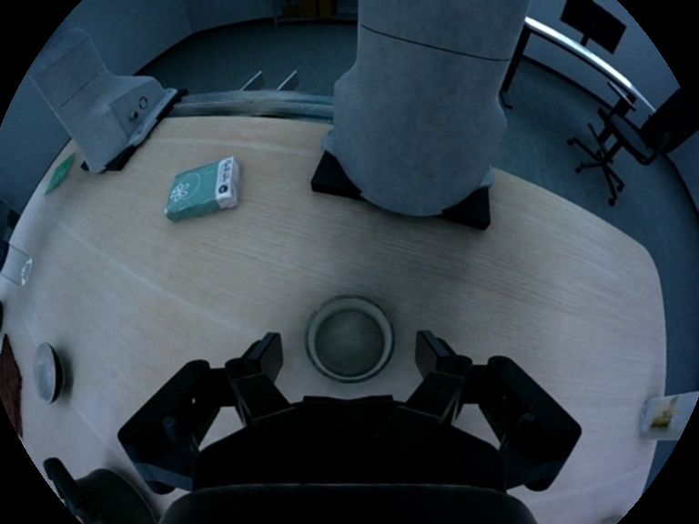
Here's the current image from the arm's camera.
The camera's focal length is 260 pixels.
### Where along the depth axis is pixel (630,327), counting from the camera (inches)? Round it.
7 inches

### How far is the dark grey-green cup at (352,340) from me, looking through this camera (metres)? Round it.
0.18 metres

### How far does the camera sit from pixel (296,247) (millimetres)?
217 millimetres

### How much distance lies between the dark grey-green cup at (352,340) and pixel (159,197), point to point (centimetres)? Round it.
27 centimetres

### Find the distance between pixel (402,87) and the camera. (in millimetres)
130 millimetres

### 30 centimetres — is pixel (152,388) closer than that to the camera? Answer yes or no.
yes

